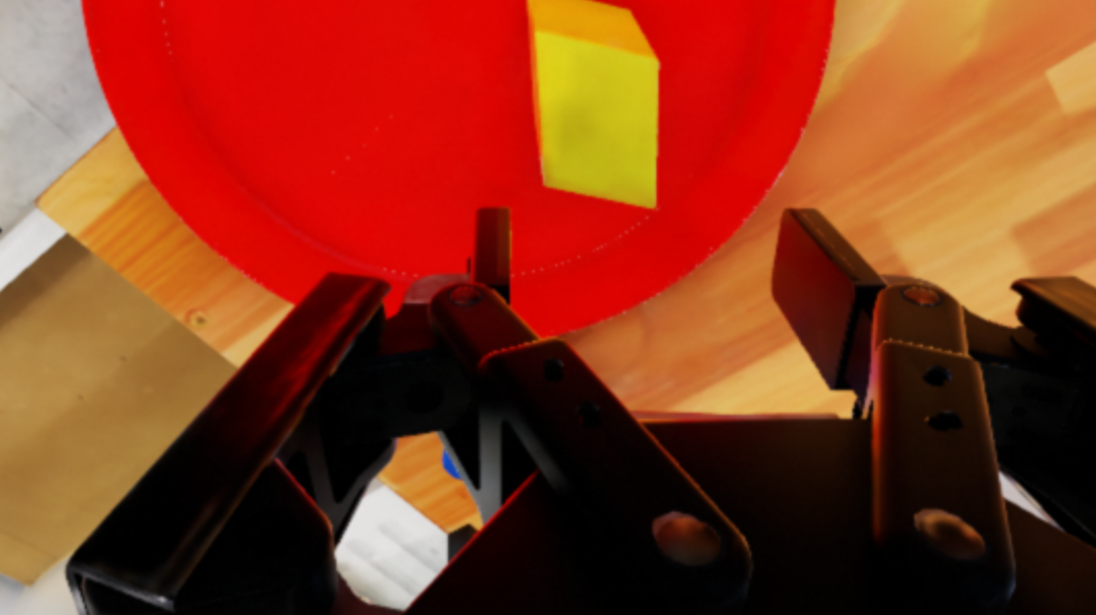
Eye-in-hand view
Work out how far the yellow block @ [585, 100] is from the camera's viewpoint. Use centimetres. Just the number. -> 18
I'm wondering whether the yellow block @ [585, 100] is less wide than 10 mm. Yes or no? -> no
